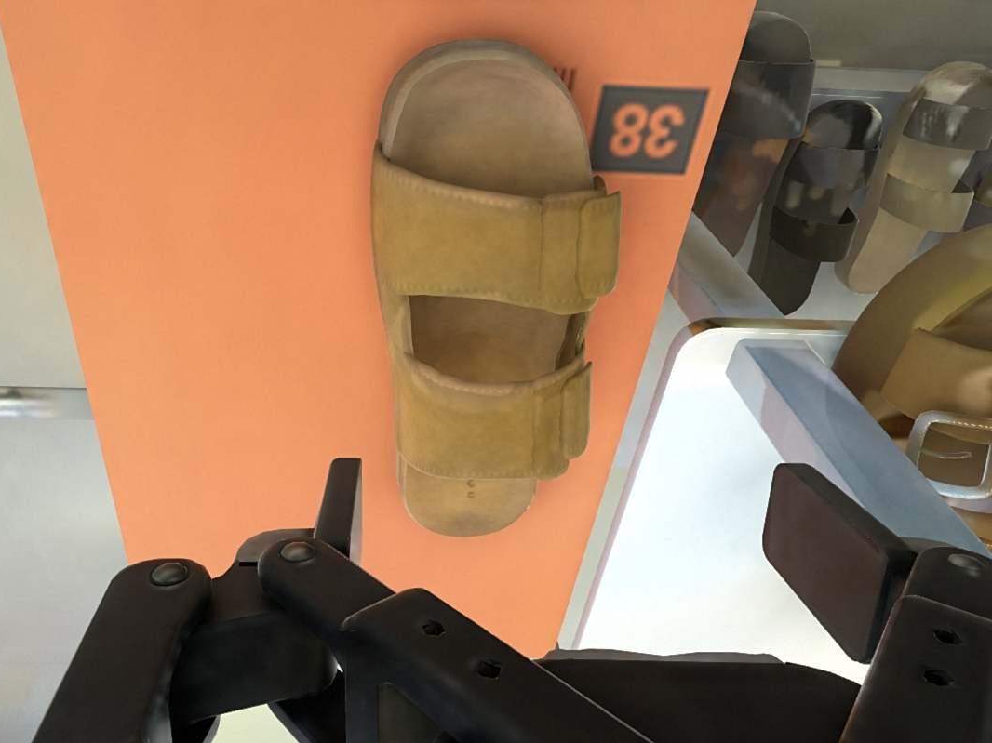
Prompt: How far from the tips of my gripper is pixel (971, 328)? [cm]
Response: Roughly 24.5 cm

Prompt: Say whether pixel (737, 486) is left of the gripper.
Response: No

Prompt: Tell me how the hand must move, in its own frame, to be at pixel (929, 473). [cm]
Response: Right by 21.3 cm; down by 7.8 cm; forward by 17.0 cm

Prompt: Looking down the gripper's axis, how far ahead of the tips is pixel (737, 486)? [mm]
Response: Roughly 216 mm

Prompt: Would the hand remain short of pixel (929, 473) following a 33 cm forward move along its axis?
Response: No

